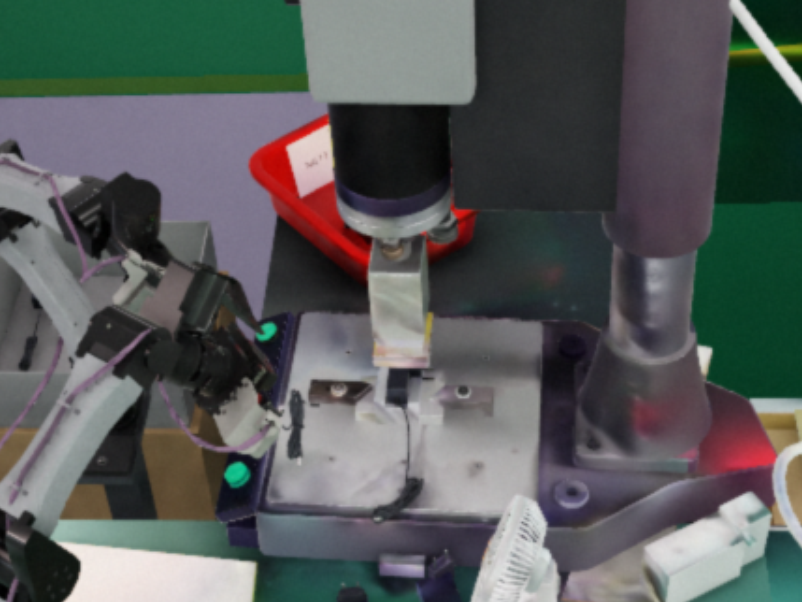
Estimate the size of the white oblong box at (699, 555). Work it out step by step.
True size: about 17.9 cm
Edges: (643, 587), (771, 517)
Apparent size = sqrt((771 - 643)^2 + (587 - 517)^2) = 146 px
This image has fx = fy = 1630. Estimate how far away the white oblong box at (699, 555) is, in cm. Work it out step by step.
Distance = focal length * true size / apparent size = 1630 * 17.9 / 146 = 199.8 cm
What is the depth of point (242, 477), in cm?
211.0
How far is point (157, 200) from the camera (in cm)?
190.0
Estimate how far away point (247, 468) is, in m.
2.119
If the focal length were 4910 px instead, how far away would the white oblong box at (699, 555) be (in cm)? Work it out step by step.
Distance = focal length * true size / apparent size = 4910 * 17.9 / 146 = 602.0 cm
